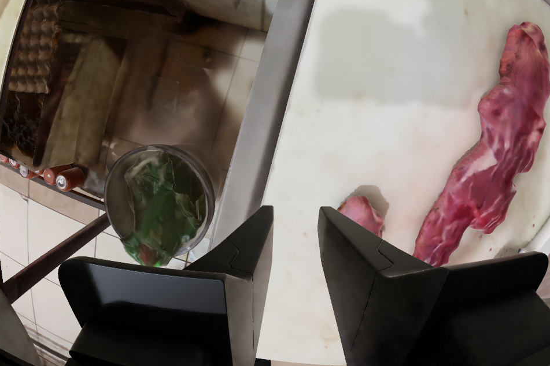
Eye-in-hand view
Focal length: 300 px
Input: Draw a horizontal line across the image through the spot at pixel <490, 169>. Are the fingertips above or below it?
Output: The fingertips appear below the spot at pixel <490, 169> in the image.
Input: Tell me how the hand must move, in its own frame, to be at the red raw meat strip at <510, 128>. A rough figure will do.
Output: Should be 8 inches right, 1 inch up and 5 inches forward.
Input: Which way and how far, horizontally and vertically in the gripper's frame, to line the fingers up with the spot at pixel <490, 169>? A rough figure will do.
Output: The alignment correction needed for the spot at pixel <490, 169> in the gripper frame is 7 inches right and 1 inch down.
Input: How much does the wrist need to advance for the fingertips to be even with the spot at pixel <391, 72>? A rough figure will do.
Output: The spot at pixel <391, 72>: 6 inches.
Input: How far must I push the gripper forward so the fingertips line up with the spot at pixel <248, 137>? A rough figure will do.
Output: 5 inches ahead.
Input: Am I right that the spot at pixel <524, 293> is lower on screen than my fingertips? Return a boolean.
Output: True.
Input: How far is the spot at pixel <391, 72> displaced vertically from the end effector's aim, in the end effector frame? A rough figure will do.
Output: About 2 inches up.
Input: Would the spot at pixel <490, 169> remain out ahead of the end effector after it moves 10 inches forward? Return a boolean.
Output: False
